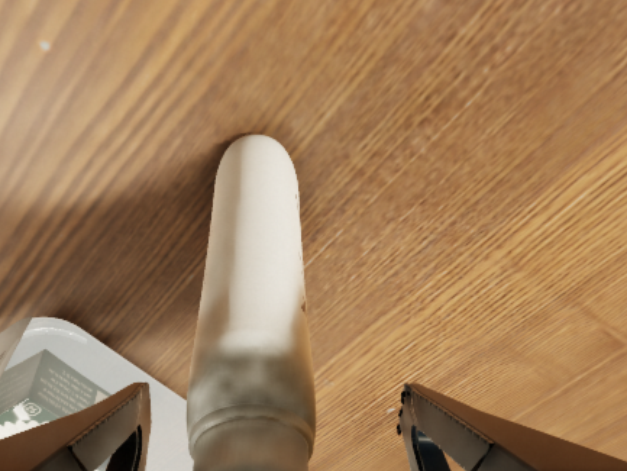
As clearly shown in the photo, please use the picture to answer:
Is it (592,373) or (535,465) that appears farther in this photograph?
(592,373)

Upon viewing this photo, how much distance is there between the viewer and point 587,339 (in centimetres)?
28.0

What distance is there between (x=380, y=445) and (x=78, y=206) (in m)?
0.208

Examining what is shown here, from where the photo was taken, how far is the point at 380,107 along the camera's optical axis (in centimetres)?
19.8

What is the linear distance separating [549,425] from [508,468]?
0.248 metres

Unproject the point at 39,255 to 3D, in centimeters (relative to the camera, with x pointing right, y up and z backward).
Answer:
(-10.8, -0.8, -22.9)

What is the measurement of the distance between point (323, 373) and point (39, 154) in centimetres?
16.1

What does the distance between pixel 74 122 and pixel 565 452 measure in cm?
16.8

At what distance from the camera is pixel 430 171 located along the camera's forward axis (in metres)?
0.215

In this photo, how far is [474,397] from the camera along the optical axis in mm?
305

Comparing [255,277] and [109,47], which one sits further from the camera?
[109,47]

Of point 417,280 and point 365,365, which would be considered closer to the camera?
point 417,280

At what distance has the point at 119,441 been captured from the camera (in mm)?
129

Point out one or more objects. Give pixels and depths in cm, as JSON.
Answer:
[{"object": "white bottle", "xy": [262, 368], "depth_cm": 12.9}]

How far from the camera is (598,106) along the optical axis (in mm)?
203

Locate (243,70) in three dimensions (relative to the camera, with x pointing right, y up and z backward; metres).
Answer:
(-0.022, 0.052, -0.186)

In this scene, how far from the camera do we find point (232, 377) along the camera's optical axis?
0.129m

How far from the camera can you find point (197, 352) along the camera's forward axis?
5.27 inches
